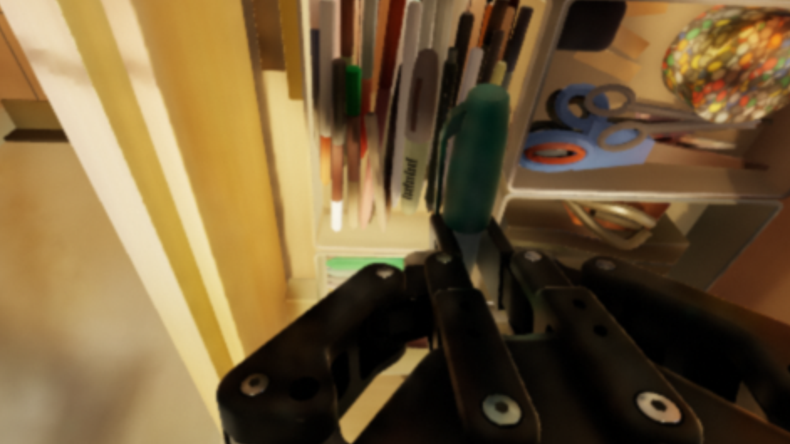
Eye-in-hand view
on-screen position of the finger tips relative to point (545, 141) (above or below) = below
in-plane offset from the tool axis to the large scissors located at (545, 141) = 9.6 cm to the right / 0.5 cm up
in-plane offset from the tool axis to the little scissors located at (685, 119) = 20.2 cm to the right / 2.2 cm up
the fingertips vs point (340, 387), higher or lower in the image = higher
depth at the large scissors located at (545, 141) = 31.4 cm
